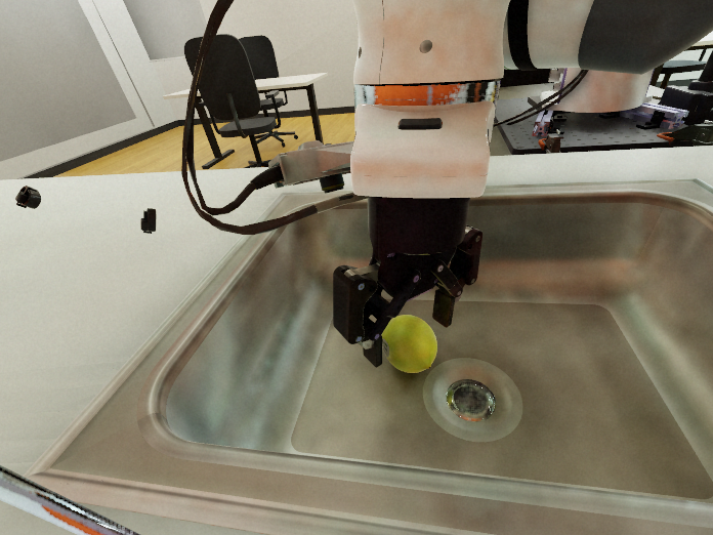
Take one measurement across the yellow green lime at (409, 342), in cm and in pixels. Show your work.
Actual span: about 5.6 cm
Opposite edges: (409, 314), (409, 373)
Span in pixels = 373 - 314 = 59 px
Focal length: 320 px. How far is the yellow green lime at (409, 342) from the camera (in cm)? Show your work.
Depth = focal length * actual span / span in pixels = 320 * 5.6 / 59 = 30.4 cm
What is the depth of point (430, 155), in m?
0.140
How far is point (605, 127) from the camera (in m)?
0.603
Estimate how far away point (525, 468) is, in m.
0.245
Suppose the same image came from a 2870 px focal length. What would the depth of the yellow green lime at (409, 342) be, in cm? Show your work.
Depth = focal length * actual span / span in pixels = 2870 * 5.6 / 59 = 272.4 cm
